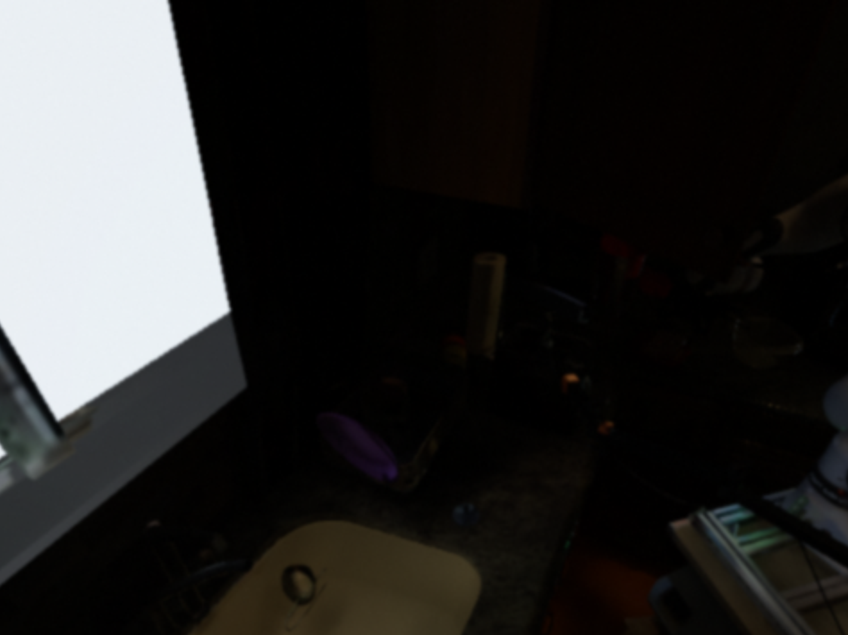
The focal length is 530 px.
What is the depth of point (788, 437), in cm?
146.0
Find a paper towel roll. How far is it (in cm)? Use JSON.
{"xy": [476, 333], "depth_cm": 148.5}
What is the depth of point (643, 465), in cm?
172.2
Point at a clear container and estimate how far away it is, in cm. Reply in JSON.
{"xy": [766, 344], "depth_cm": 157.9}
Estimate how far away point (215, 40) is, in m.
0.70
